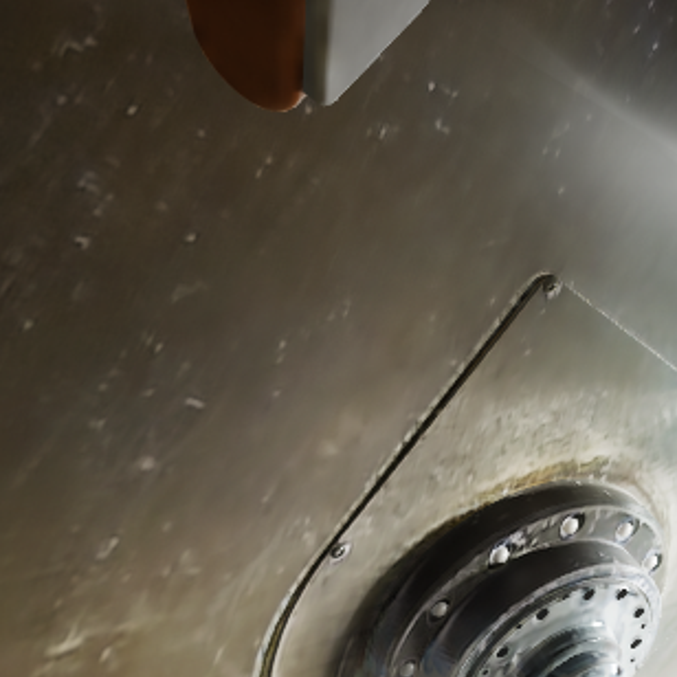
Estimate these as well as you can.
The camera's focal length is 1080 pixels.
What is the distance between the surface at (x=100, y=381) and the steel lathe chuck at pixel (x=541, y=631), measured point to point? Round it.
about 27 centimeters
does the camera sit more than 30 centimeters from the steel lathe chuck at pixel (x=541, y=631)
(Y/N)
Y
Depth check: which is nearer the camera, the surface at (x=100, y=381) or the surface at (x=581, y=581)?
the surface at (x=100, y=381)
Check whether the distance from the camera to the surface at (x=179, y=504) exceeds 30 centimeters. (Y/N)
Y
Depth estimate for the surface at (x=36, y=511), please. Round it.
about 45 centimeters
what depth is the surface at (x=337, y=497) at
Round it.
about 51 centimeters
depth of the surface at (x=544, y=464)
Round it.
about 56 centimeters
